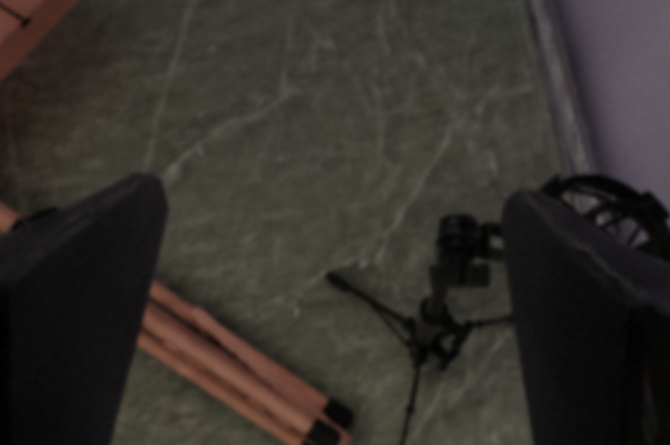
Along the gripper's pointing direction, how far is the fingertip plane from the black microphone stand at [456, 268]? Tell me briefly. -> The black microphone stand at [456, 268] is 80mm ahead.
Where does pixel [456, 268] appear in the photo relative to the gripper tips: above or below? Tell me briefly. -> Pixel [456, 268] appears below the gripper tips in the photo.
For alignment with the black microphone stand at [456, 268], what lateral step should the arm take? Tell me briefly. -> Around 47mm right.
